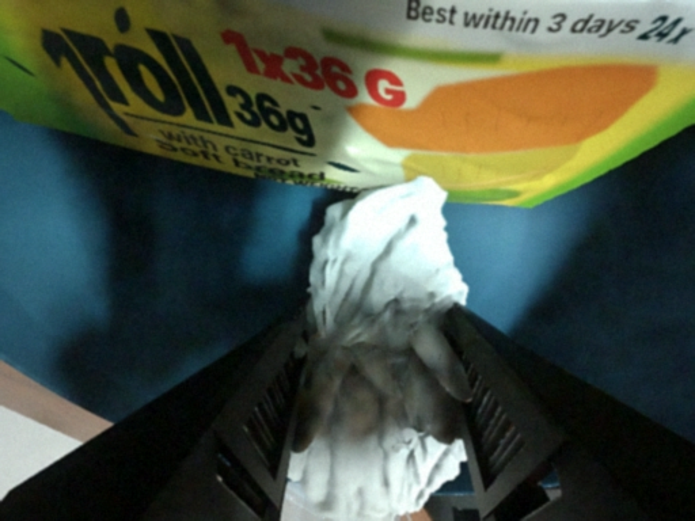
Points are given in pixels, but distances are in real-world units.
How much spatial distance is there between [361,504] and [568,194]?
136 millimetres

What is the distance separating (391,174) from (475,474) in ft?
0.281

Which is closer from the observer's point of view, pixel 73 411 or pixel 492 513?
pixel 492 513

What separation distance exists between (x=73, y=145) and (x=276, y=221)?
56mm

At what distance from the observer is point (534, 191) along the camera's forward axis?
0.225 ft

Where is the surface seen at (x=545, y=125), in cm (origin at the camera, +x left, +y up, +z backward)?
(-4.0, 2.7, -4.8)

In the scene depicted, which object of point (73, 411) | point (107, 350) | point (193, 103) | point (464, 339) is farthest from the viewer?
point (73, 411)

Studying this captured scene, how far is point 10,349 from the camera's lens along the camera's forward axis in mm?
69

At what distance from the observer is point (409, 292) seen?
2.90 inches

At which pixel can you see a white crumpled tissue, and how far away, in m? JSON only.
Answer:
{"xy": [369, 436], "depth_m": 0.094}

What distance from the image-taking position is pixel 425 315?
7.9 centimetres

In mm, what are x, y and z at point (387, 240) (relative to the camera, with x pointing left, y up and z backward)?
(-12, 6, -70)

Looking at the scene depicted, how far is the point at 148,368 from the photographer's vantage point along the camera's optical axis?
0.328ft

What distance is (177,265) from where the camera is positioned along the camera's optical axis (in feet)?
0.333

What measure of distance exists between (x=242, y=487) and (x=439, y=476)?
0.085 meters

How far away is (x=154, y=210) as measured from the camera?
0.087 metres

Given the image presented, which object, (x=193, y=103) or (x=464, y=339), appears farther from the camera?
(x=464, y=339)

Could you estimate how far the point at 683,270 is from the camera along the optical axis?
6.5 centimetres
